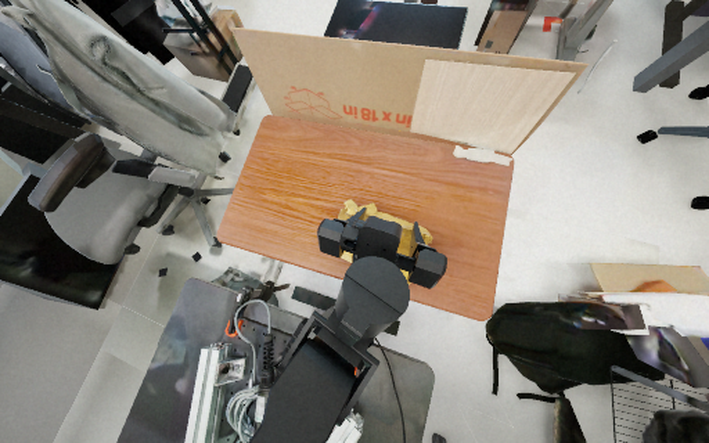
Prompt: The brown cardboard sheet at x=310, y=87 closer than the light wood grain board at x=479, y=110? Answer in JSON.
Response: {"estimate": false}

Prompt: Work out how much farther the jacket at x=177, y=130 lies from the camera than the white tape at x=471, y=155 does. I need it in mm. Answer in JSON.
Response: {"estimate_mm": 380}

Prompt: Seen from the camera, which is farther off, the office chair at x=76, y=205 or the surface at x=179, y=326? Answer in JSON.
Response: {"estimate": "office chair at x=76, y=205"}

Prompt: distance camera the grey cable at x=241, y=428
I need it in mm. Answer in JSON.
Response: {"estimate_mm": 396}

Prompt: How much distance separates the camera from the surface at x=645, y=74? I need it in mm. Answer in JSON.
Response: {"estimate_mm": 1134}

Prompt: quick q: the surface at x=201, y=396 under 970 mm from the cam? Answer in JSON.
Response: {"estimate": true}

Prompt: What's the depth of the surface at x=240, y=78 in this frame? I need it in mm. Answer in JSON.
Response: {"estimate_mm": 1456}

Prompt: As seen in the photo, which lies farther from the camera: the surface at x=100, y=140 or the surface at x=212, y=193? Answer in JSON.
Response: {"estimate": "surface at x=212, y=193"}

